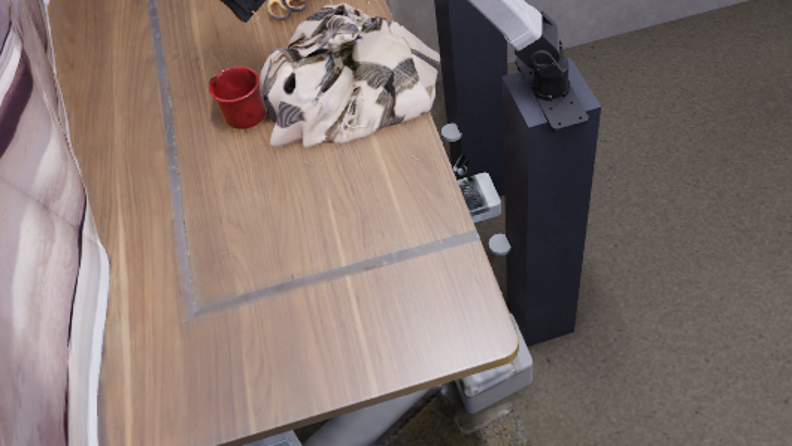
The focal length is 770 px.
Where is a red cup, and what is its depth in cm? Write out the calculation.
Location: (231, 90)
Opposite edges: (226, 68), (254, 125)
Apparent size = √((254 - 226)² + (125 - 68)²) = 64 px
True size ≈ 11.5 cm
Distance from the camera = focal length × true size / apparent size = 770 × 11.5 / 64 = 138.4 cm
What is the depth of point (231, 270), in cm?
122.9
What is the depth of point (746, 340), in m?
2.03
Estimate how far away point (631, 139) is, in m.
2.48
